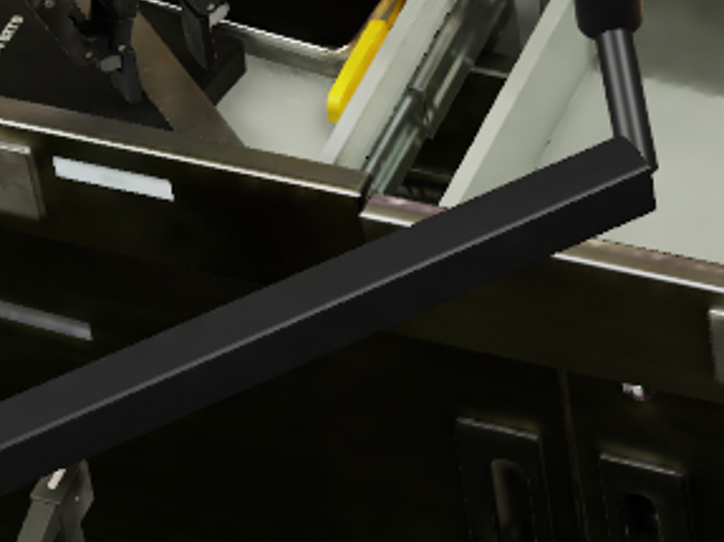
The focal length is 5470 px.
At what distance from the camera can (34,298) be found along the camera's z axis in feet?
10.55

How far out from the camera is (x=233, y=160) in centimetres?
275.3

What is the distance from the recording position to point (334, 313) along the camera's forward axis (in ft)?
7.22

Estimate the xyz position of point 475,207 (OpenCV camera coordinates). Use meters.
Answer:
(0.046, -0.026, 2.228)

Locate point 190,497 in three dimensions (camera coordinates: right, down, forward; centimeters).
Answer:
(-10.3, 13.7, 329.7)

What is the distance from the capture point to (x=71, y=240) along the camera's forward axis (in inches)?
111.88

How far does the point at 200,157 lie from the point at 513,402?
1.345 feet

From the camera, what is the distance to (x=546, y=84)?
2.83 metres

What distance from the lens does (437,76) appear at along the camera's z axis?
9.308 ft

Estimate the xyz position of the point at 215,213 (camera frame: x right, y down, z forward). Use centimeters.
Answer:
(-7.4, -2.9, 277.8)

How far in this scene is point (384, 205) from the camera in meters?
2.72

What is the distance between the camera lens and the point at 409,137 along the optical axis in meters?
2.82

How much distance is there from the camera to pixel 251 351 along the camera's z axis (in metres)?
2.19

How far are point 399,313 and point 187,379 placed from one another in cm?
9.4
